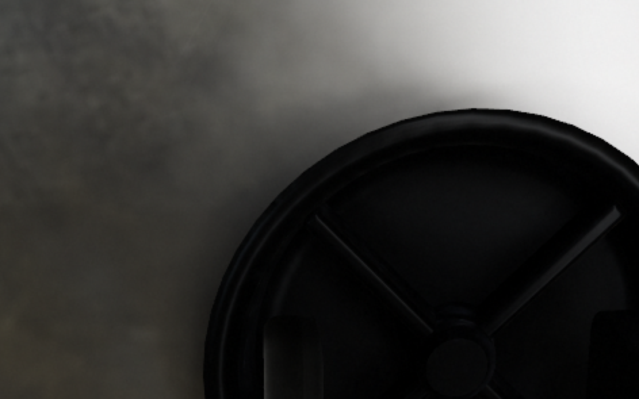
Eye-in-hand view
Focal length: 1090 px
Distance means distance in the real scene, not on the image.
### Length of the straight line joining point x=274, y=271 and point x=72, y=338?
About 4.1 cm.

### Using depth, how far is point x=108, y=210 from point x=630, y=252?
About 9.0 cm.

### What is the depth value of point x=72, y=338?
About 19.4 cm.

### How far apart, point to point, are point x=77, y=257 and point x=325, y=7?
About 6.1 cm.

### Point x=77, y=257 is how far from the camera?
About 19.1 cm.

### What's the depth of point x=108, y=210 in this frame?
About 18.9 cm.

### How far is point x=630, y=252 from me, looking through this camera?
About 18.5 cm.

